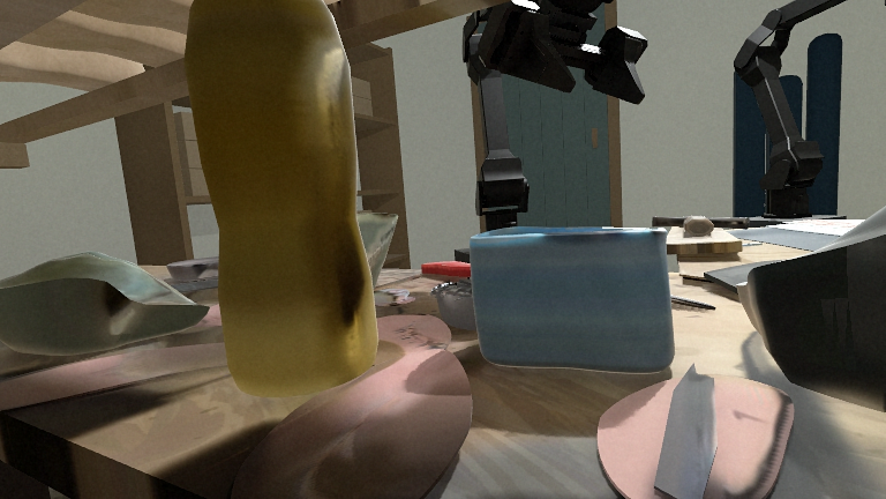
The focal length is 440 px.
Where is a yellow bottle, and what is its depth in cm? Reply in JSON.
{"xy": [283, 72], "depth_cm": 20.4}
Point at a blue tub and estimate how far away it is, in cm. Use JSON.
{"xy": [586, 312], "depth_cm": 22.2}
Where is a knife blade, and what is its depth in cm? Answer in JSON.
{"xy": [691, 464], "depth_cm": 14.7}
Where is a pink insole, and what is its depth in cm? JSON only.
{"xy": [61, 378], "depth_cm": 28.2}
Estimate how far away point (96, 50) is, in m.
0.416
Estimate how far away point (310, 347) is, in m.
0.220
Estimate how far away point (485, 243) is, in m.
0.239
